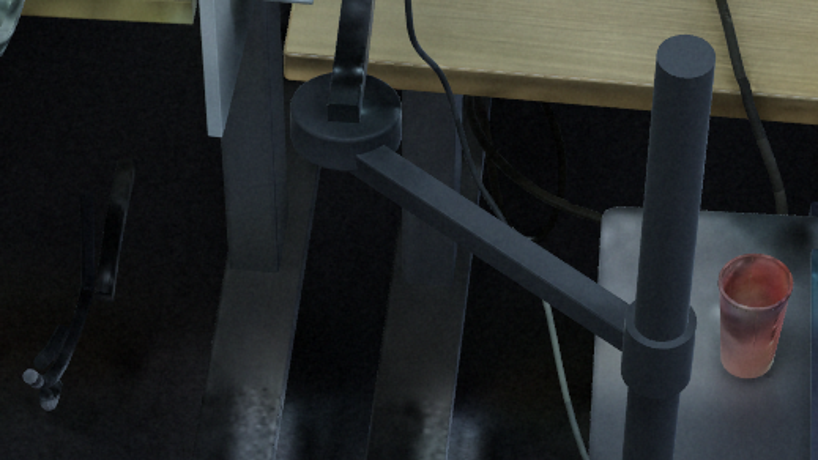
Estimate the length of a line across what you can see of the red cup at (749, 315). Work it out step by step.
True span ~ 4.5 cm
Edge pixels: (720, 315), (784, 315)
Span in the image = 784 - 720 = 64 px
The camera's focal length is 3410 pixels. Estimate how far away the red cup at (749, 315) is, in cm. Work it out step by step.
Distance = focal length * true span / span in the image = 3410 * 4.5 / 64 = 239.8 cm
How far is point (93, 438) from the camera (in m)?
3.296
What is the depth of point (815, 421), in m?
2.400
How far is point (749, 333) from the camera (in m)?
2.388
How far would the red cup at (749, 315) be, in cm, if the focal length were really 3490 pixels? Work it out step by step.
Distance = focal length * true span / span in the image = 3490 * 4.5 / 64 = 245.4 cm
